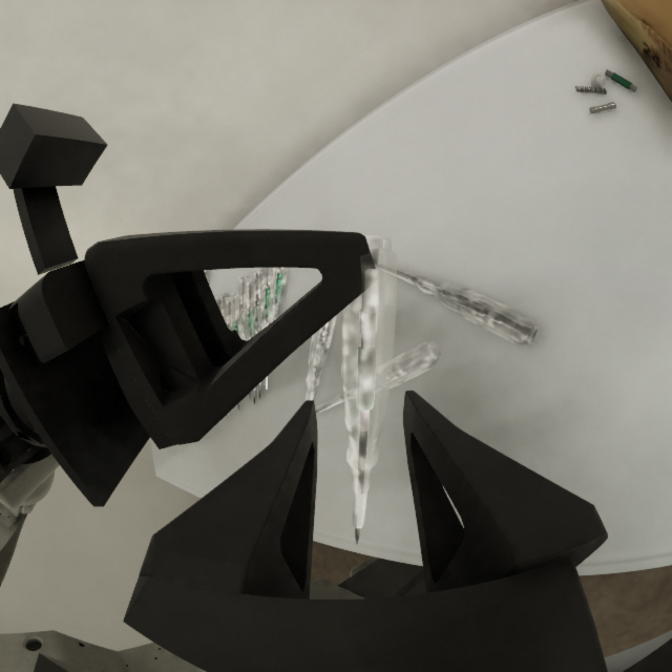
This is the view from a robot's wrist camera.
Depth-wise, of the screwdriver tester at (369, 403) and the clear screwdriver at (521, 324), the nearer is the screwdriver tester.
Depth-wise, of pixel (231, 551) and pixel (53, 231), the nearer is pixel (231, 551).
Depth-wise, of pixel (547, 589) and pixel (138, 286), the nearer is pixel (547, 589).
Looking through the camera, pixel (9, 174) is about 0.063 m away.
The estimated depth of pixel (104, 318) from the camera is 0.076 m.
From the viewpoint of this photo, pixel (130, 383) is 0.084 m away.
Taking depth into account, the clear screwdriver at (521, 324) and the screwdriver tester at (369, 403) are 0.111 m apart.
